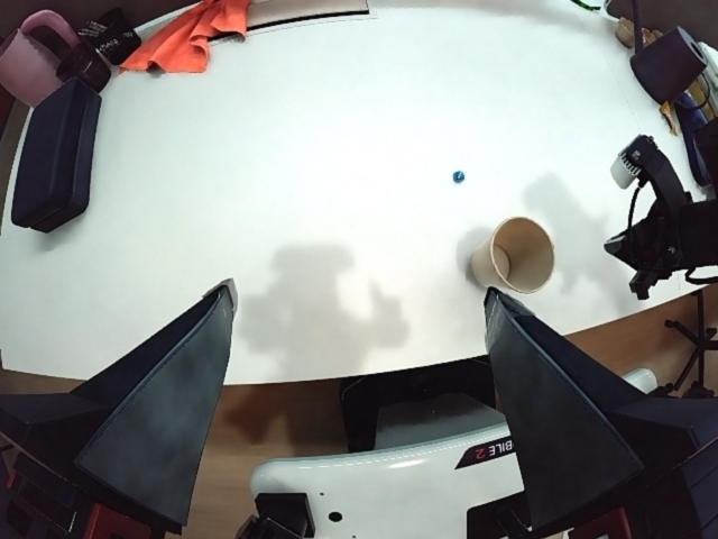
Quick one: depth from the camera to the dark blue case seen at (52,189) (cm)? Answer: 29.6 centimetres
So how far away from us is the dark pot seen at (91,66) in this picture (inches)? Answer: 13.6 inches
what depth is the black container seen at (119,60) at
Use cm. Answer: 41.3 centimetres
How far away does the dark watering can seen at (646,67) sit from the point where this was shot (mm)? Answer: 376 millimetres
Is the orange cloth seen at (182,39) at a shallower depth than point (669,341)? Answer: yep
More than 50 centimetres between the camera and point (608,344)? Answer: yep
